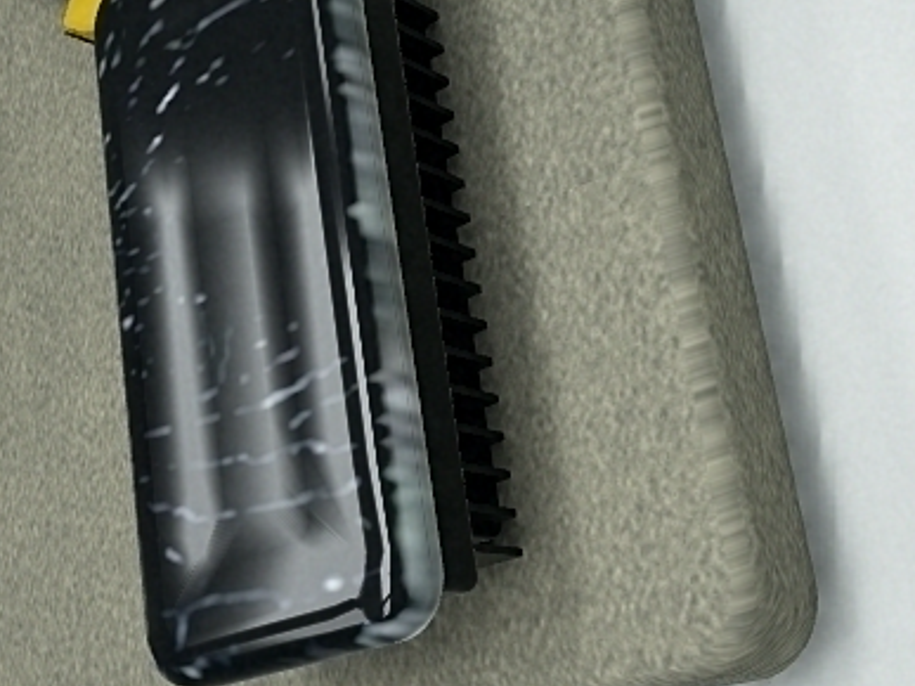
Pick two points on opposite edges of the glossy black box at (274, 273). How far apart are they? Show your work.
True span ~ 10.2 cm
Edge pixels: (115, 298), (463, 244)
Span in pixels = sqrt((463 - 115)**2 + (298 - 244)**2) = 352 px
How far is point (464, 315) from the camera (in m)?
0.424
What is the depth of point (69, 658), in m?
0.532
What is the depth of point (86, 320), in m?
0.550
